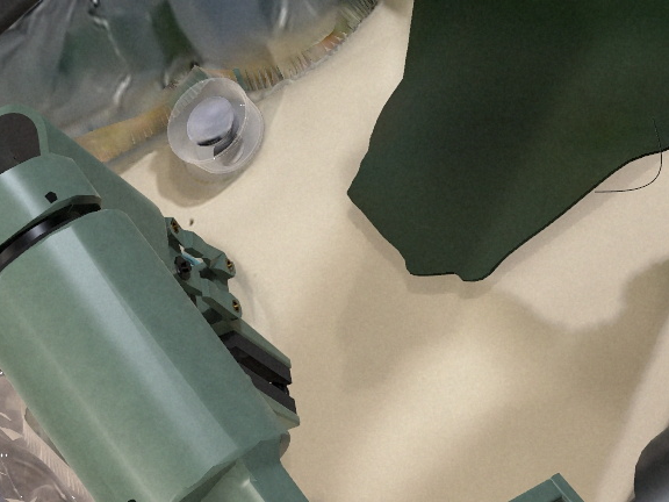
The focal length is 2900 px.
<question>farther from camera: the point at x=40, y=411 than the point at x=6, y=76?
A) No
B) Yes</question>
<answer>A) No</answer>
<question>which of the point at x=209, y=488 and the point at x=602, y=29 does the camera see from farther away
A) the point at x=209, y=488
B) the point at x=602, y=29</question>
<answer>B) the point at x=602, y=29</answer>
<question>So which is further, the pale disc at x=210, y=120 or the point at x=191, y=467?
A) the point at x=191, y=467
B) the pale disc at x=210, y=120</question>
<answer>B) the pale disc at x=210, y=120</answer>
<question>how far away is the point at x=98, y=133 from the camera in this shot
A) 54.3 in
B) 105.4 in</question>
<answer>A) 54.3 in</answer>
<question>The point at x=160, y=288 is how far from the camera?
A) 128.8 in
B) 68.1 in
C) 36.0 in
D) 19.0 in</question>
<answer>C) 36.0 in</answer>
<question>What's the straight distance from the point at x=98, y=133 over to the pale disc at x=210, y=120?
A) 2.3 in
B) 1.1 in
C) 4.5 in</question>
<answer>A) 2.3 in</answer>
